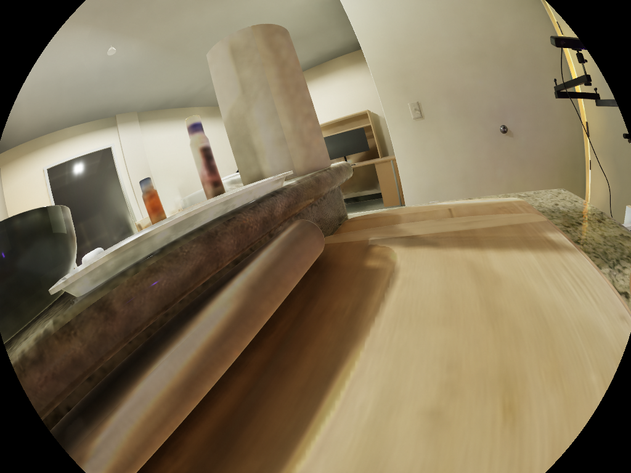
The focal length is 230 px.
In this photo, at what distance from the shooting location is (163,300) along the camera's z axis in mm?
115

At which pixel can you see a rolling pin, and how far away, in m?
(152, 390), 0.066 m

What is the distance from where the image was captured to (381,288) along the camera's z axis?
0.517 feet

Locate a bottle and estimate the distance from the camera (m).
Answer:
(203, 147), 0.382 m

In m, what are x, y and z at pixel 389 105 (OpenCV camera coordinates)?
(0.494, -0.871, 1.284)

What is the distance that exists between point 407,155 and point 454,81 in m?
0.631

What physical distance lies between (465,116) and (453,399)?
1.610m

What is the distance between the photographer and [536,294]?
8.9 cm

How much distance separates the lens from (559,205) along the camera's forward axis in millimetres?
211

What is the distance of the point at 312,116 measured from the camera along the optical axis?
33.0cm

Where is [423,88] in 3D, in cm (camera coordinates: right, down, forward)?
(69.9, -95.8, 113.6)

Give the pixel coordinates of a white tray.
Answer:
(79, 274)

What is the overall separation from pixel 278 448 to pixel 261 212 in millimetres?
181

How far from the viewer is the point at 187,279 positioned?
0.132 meters

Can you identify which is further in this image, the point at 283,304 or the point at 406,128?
the point at 406,128

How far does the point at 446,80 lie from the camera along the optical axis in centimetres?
104.3

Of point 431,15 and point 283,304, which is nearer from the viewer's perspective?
point 283,304

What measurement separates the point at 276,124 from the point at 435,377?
1.113ft

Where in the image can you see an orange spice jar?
(155, 205)

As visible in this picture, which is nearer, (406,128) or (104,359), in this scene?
(104,359)

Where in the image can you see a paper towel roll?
[251, 65]

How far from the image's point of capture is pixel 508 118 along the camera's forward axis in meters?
0.952
